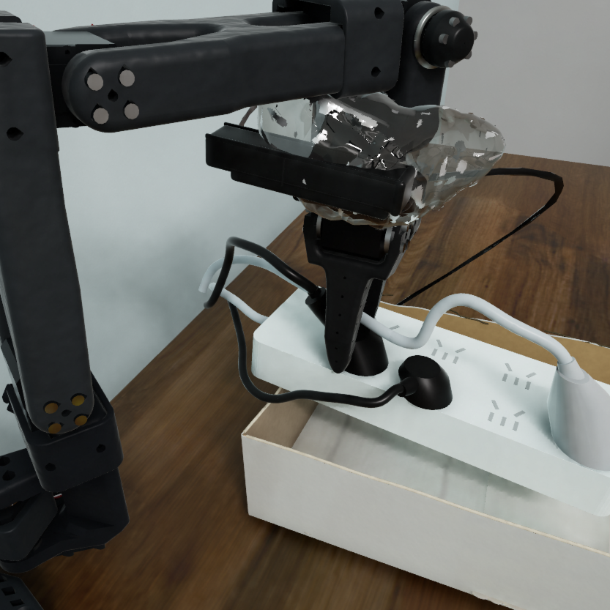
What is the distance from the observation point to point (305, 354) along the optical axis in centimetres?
34.4

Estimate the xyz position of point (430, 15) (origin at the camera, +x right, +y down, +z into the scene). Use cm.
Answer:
(4.9, -11.2, 24.4)

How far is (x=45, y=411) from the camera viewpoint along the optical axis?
0.22m

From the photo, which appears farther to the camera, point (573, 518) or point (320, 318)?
point (573, 518)

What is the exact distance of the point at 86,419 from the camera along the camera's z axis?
234 millimetres

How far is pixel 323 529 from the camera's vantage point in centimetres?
33.4

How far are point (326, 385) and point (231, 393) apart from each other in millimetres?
132

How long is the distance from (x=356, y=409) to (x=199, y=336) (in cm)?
21.4

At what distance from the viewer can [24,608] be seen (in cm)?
26.7

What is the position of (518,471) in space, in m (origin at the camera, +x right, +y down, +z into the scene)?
(0.108, 0.084, 0.311)

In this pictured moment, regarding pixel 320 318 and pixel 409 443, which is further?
pixel 409 443

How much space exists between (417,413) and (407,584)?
0.09 meters

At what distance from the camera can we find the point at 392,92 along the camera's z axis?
26.3 centimetres

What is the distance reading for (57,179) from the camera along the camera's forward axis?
0.20m

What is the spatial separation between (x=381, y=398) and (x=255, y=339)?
86 millimetres

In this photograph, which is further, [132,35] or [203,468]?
[203,468]

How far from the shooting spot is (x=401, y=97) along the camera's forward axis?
0.26 metres
